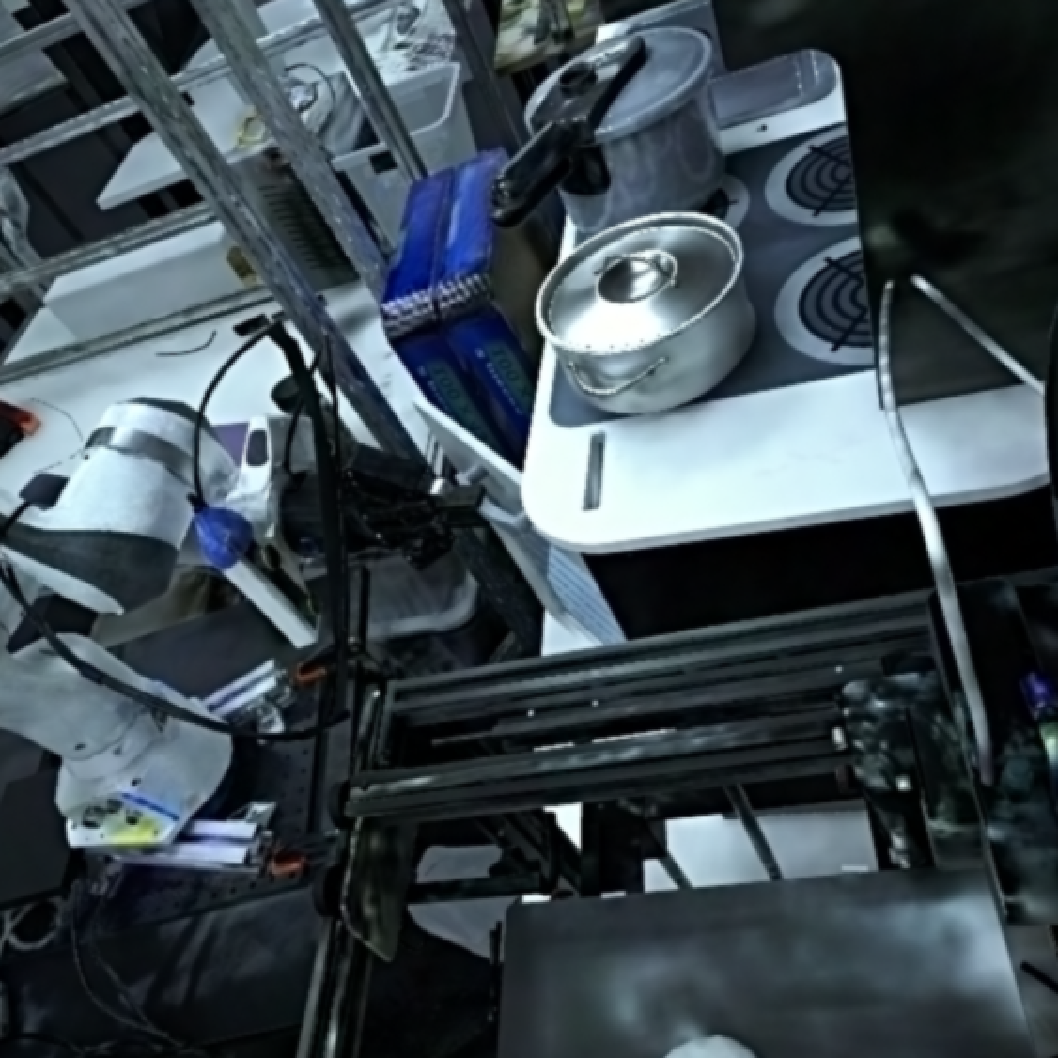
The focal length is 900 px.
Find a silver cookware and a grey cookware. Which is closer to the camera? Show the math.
Silver cookware: at (669, 290), depth ≈ 48.2 cm
Grey cookware: at (675, 70), depth ≈ 55.9 cm
Compare the depths: 48.2 < 55.9
Closer: silver cookware
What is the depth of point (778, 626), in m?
0.446
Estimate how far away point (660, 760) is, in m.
0.397
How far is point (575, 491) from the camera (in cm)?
49.6
